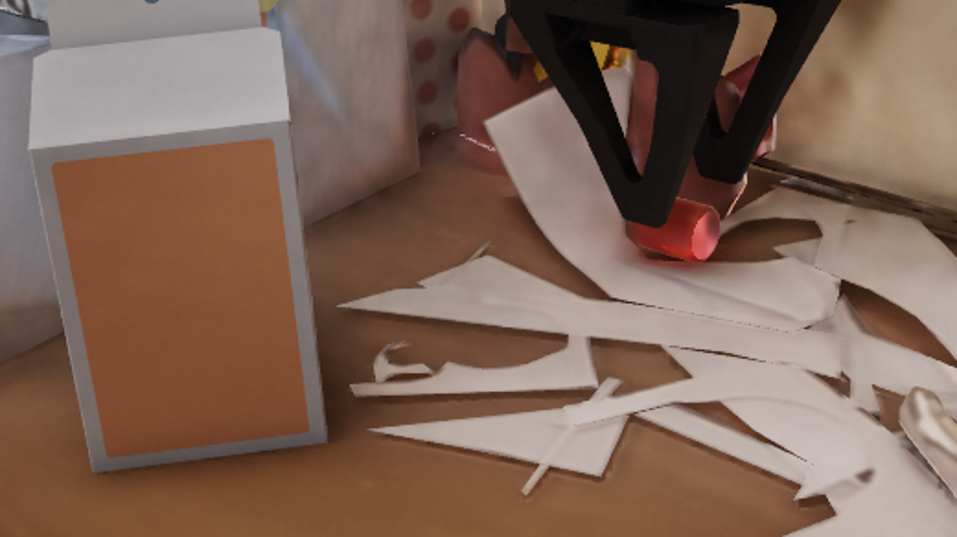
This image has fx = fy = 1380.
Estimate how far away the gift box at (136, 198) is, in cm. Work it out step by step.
True size ≈ 6.2 cm
Opposite edges: (40, 210), (297, 180)
Size in pixels = √((297 − 40)² + (210 − 180)²) = 259 px
Depth = focal length × true size ÷ size in pixels = 1380 × 6.2 ÷ 259 = 33.0 cm
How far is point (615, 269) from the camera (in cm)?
43.4
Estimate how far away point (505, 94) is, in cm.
53.9
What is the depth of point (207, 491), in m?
0.350
